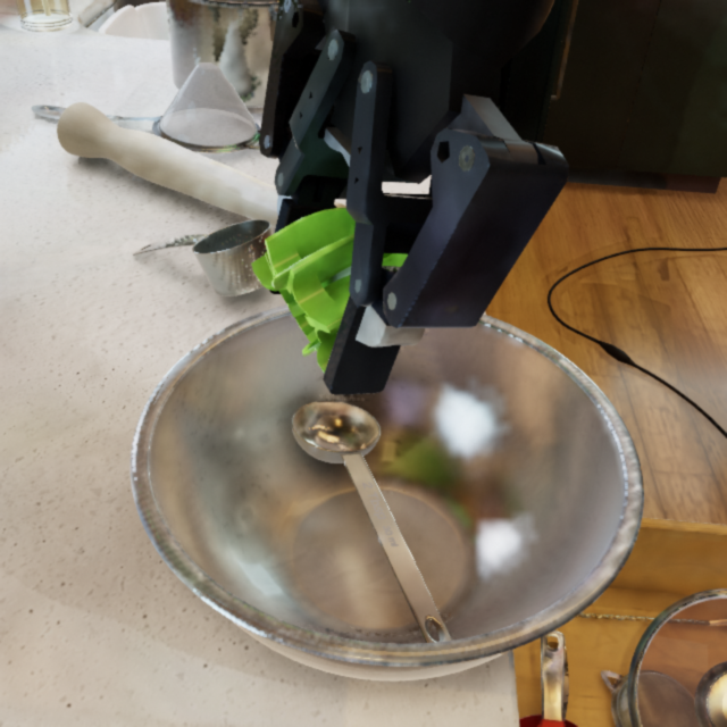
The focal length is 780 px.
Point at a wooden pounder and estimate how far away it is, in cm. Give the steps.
Location: (143, 159)
Endpoints: (161, 186), (179, 145)
Size in the image = sqrt((179 - 161)^2 + (186 - 145)^2) = 45 px
Real size ≈ 3.4 cm
Distance = focal length * real size / size in the image = 780 * 3.4 / 45 = 58.9 cm
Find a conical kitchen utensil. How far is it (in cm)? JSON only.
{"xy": [210, 97], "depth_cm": 67.0}
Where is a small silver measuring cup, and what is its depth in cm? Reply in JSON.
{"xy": [230, 245], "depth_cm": 53.0}
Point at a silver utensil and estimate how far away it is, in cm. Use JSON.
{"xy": [326, 423], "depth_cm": 39.2}
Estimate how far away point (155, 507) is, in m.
0.274
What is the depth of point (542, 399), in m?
0.363
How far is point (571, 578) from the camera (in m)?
0.304
